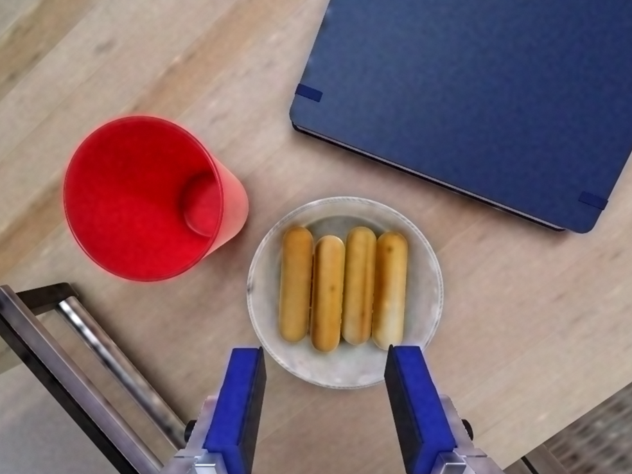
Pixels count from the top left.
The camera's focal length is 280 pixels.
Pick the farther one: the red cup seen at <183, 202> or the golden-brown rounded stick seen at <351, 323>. The red cup.
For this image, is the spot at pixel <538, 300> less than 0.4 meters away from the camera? Yes.
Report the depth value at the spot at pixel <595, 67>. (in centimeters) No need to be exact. About 17 centimeters.
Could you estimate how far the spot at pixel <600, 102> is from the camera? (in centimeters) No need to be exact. About 18 centimeters.
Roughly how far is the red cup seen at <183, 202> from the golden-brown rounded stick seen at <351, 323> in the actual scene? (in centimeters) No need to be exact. About 15 centimeters.
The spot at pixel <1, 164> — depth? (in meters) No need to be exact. About 0.22 meters.
